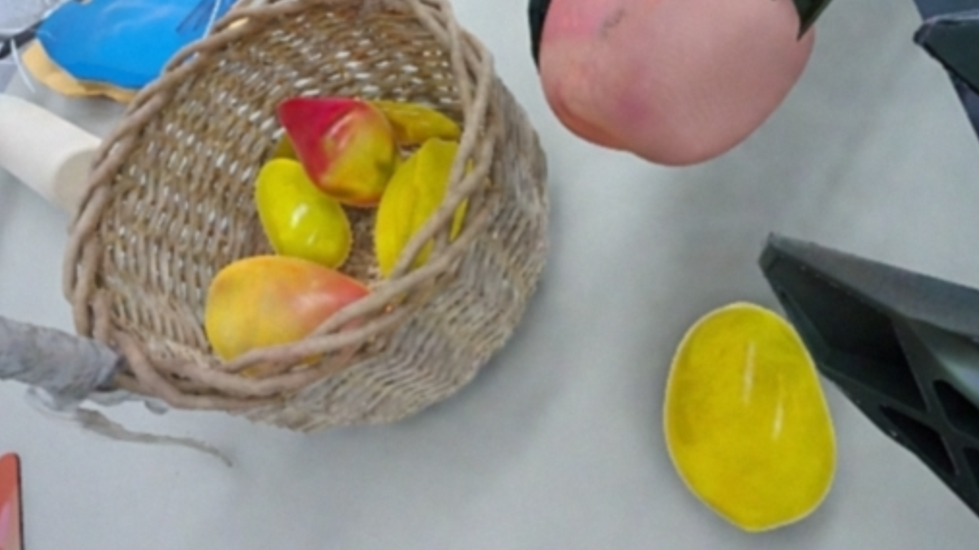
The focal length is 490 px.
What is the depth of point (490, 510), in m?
0.214
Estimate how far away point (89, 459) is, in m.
0.292
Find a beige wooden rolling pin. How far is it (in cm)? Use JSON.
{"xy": [18, 126], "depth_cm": 37.8}
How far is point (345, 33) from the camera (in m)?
0.261
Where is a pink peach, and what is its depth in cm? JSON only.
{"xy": [643, 84], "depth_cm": 9.0}
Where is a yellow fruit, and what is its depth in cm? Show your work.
Location: (740, 405)
Edge pixels: (667, 444), (821, 393)
Span in pixels = √((821 - 667)² + (444 - 393)²) = 162 px
Physical span ≈ 5.3 cm
Depth = focal length · physical span / span in pixels = 490 · 5.3 / 162 = 16.0 cm
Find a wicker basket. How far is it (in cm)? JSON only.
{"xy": [372, 368], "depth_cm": 17.1}
